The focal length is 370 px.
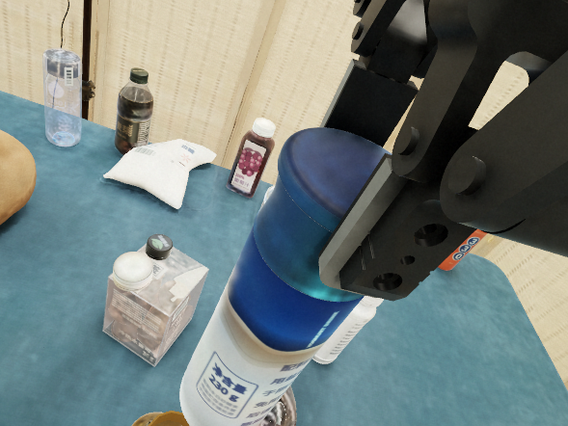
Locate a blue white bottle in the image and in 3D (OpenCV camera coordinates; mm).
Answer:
[272,337], at (-4, 43, 127)

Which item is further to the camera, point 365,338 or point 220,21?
point 220,21

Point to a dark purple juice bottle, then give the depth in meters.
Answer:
[260,147], 0.683 meters

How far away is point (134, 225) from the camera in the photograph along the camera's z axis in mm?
603

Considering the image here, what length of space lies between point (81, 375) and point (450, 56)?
1.601ft

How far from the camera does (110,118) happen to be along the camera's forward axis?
4.459 feet

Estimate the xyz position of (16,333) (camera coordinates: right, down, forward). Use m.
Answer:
(-0.310, 0.140, 0.423)

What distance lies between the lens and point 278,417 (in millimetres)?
409

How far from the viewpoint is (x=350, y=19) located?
1068mm

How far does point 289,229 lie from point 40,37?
1.470 meters

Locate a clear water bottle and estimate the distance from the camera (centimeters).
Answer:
(57, 124), 63.9 centimeters

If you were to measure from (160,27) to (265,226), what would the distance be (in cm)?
125.9

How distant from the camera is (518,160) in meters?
0.041

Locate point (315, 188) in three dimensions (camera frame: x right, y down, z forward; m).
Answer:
(0.008, -0.006, 0.094)

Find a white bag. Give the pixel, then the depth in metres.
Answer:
(158, 169), 0.664 metres

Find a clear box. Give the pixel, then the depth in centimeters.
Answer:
(173, 297), 40.3 centimeters

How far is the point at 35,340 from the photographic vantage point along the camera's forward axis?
0.425 metres

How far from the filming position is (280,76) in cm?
120.1

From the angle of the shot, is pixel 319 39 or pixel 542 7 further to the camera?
pixel 319 39

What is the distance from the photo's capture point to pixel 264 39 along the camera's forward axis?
1143 mm

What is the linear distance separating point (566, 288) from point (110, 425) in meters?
1.353
